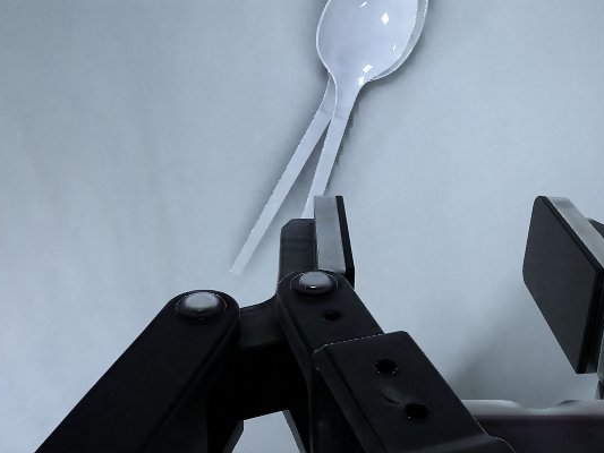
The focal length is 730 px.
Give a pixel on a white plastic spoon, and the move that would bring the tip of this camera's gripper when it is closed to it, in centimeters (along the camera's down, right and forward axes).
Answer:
[330, 95], offset (-5.5, -1.8, 13.2)

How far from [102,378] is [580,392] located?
13.80 inches

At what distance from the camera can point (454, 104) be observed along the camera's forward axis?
1.024ft

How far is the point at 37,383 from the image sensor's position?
1.288ft

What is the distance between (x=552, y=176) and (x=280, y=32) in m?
0.137

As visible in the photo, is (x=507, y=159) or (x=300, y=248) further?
(x=507, y=159)

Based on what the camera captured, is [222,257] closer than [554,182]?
No

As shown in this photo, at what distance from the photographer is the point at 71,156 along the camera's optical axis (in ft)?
1.067

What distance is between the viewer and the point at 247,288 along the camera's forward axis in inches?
14.19

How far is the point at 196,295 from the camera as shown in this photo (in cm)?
11.6

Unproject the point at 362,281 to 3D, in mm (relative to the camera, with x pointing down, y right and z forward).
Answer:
(27, 29, 358)

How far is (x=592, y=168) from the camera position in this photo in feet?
1.072

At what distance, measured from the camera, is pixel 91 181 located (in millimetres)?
331

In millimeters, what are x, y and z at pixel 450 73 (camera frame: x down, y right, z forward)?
(-64, 62, 305)

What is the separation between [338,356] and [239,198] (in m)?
0.245

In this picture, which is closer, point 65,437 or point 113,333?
point 65,437

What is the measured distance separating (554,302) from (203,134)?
203mm

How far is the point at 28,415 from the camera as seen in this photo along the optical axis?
0.404 meters
